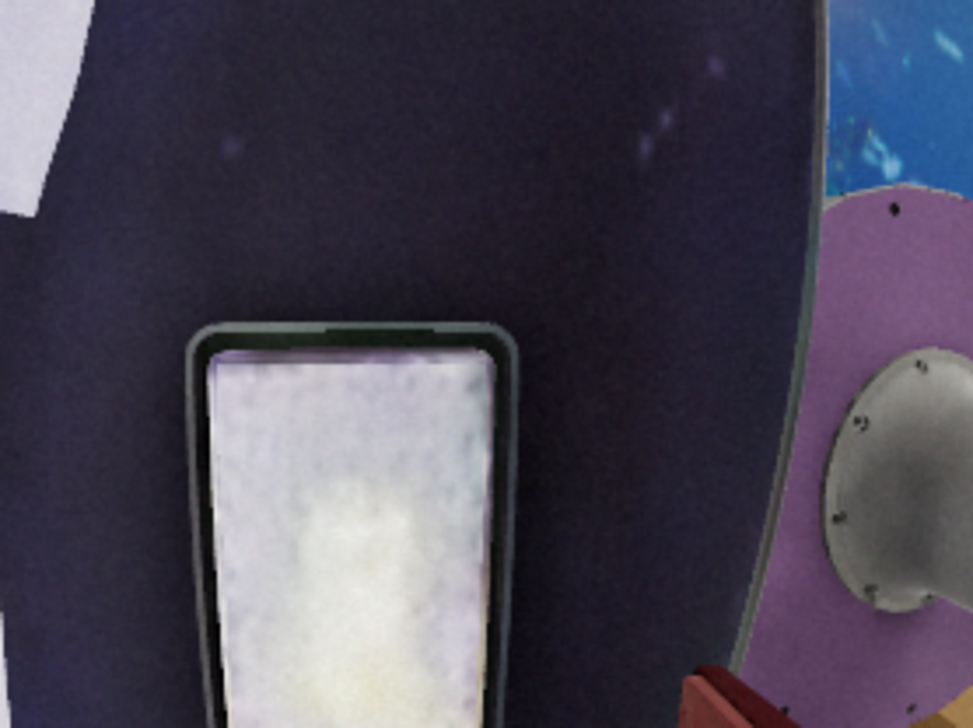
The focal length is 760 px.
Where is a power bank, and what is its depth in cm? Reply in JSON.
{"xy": [365, 425], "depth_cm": 14.3}
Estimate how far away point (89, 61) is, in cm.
14.5
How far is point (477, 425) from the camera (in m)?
0.14
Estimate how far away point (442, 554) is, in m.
0.15
